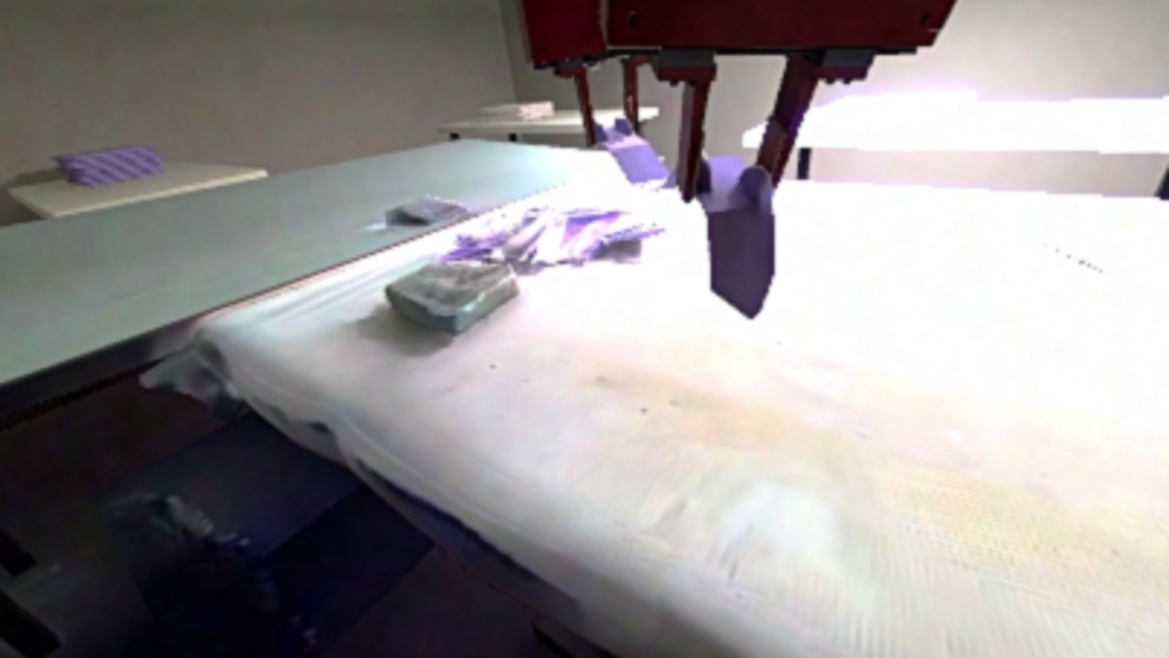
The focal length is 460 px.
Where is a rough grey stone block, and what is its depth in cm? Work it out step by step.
Location: (422, 297)
Endpoints: (409, 318), (503, 266)
Size in pixels = sqrt((503 - 409)^2 + (318 - 266)^2) = 107 px
Physical size: about 11.0 cm
Distance = focal length * physical size / size in pixels = 460 * 11.0 / 107 = 47.3 cm
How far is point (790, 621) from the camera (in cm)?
19.0
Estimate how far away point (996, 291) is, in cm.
40.8
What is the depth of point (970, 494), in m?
0.234
